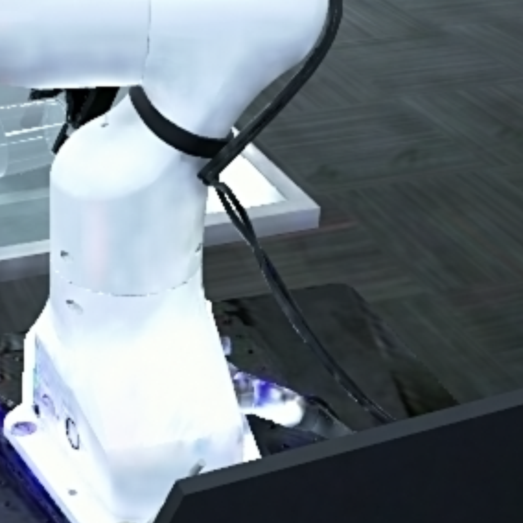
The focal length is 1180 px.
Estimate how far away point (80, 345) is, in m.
0.828
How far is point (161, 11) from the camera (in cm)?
72.1
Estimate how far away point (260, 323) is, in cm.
112.2
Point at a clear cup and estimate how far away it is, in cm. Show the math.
Location: (10, 140)
Edges: (18, 103), (29, 170)
Apparent size = sqrt((29 - 18)**2 + (170 - 103)**2) = 68 px
Physical size ~ 7.7 cm
Distance = focal length * physical size / apparent size = 1180 * 7.7 / 68 = 133.6 cm
